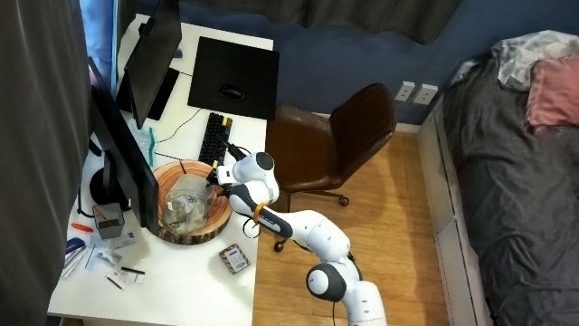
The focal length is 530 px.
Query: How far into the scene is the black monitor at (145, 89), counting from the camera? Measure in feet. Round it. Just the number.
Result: 7
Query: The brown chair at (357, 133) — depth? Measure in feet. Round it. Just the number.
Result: 9
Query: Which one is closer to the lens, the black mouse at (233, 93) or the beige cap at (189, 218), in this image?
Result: beige cap
